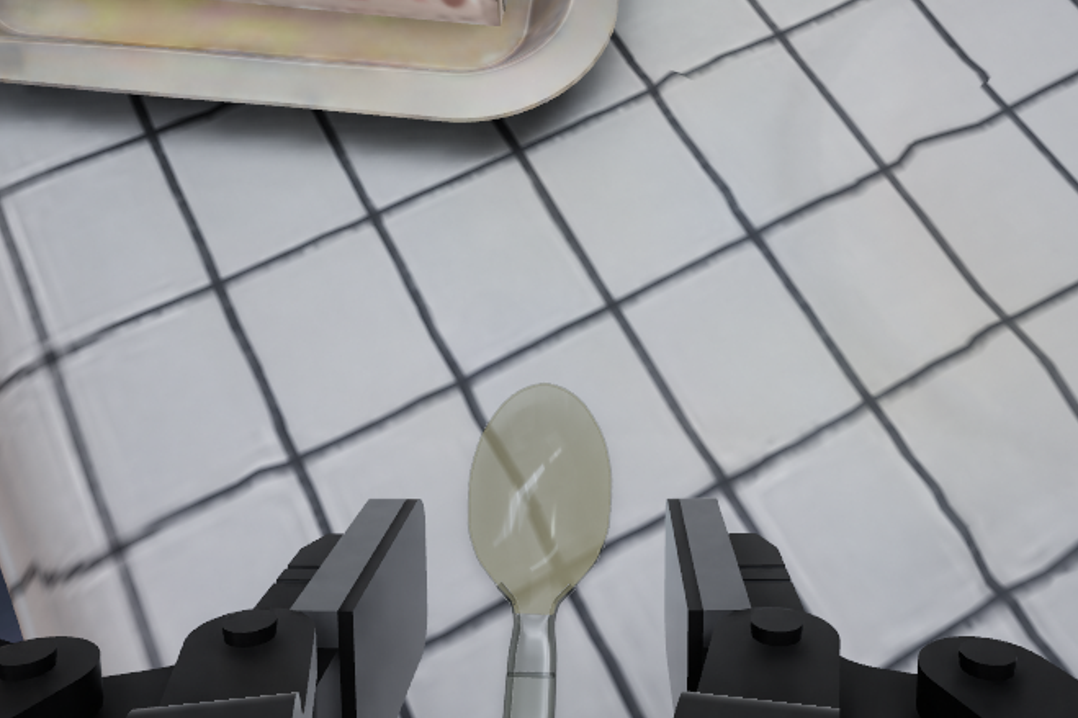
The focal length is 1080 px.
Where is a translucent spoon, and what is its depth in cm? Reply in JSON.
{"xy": [522, 476], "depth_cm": 22.6}
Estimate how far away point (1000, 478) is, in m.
0.231
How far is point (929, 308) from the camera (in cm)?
24.9
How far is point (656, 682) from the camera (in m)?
0.210
